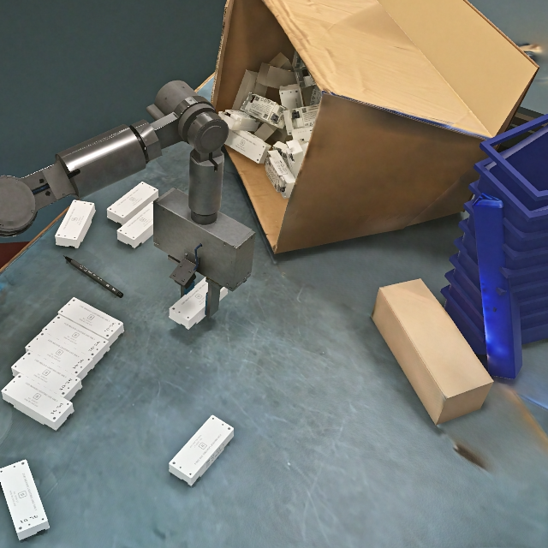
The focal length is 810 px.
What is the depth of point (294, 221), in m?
1.29
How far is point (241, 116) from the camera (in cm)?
148.8
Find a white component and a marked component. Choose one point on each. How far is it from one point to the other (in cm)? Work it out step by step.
White component: pixel (183, 315), depth ≈ 118.2 cm
Marked component: pixel (50, 402), depth ≈ 111.0 cm
Difference across the image ≈ 20.8 cm
Depth difference = 118.2 - 111.0 = 7.2 cm
Straight-line distance = √(difference across the image² + depth difference²) = √(20.8² + 7.2²) = 22.0 cm
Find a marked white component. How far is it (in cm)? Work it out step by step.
Location: (103, 327)
Edge pixels: (66, 303), (118, 335)
Apparent size = √((118 - 66)² + (335 - 303)²) = 61 px
Actual size ≈ 9.7 cm
Distance = focal length · actual size / apparent size = 810 · 9.7 / 61 = 128.8 cm
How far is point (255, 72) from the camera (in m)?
1.54
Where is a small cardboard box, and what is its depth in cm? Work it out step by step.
Location: (454, 387)
Edge pixels: (393, 284), (469, 412)
Apparent size = √((469 - 393)² + (412 - 284)²) = 149 px
Actual size ≈ 22.2 cm
Distance = focal length · actual size / apparent size = 810 · 22.2 / 149 = 120.7 cm
